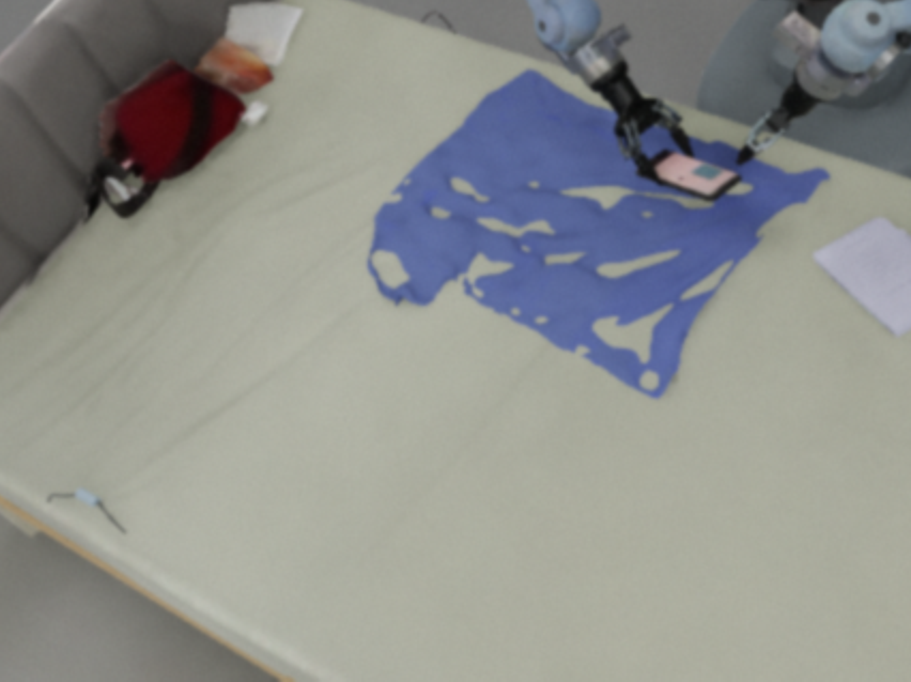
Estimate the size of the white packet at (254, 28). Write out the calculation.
Real span ≈ 12.3 cm
Edges: (226, 21), (288, 37)
Apparent span = sqrt((288 - 226)^2 + (37 - 21)^2) = 64 px
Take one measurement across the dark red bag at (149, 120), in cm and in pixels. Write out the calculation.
Real span ≈ 18.5 cm
Edges: (126, 90), (188, 170)
Apparent span = sqrt((188 - 126)^2 + (170 - 90)^2) = 101 px
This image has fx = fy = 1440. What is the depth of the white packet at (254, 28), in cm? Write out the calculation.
Depth = focal length * real span / apparent span = 1440 * 12.3 / 64 = 276.8 cm
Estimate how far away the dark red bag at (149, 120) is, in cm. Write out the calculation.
Depth = focal length * real span / apparent span = 1440 * 18.5 / 101 = 263.8 cm
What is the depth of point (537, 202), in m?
2.471
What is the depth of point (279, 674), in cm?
229.8
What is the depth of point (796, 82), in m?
2.004
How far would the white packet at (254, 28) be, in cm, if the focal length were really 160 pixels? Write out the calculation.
Depth = focal length * real span / apparent span = 160 * 12.3 / 64 = 30.8 cm
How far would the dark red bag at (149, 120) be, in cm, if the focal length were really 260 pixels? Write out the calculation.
Depth = focal length * real span / apparent span = 260 * 18.5 / 101 = 47.6 cm
